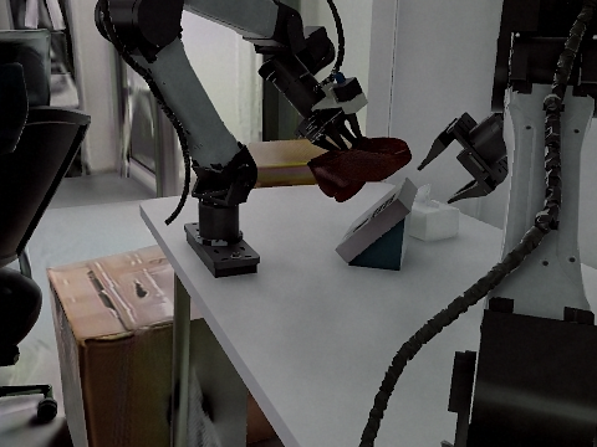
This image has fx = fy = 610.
Which one is closer up, the spot at pixel (222,232) or the spot at pixel (190,348)? the spot at pixel (222,232)
Would the spot at pixel (389,314) be more than 70 inches from the camera in this shot? no
Looking at this photo, what's the depth of the spot at pixel (120,11) (inches)? No need to be exact. 29 inches
Estimate how far from the lens the spot at pixel (39,390) is. I need it in inches. No need to be exact. 69 inches
How far does the spot at pixel (39,390) sit from the spot at pixel (190,348) (inches)? No need to be exact. 26 inches
i need the depth for the spot at pixel (495,308)
I need it in inches. No need to be exact. 14 inches
How far is the spot at pixel (222,232) away from the spot at pixel (389,314) (inches)? No need to be exact. 12 inches
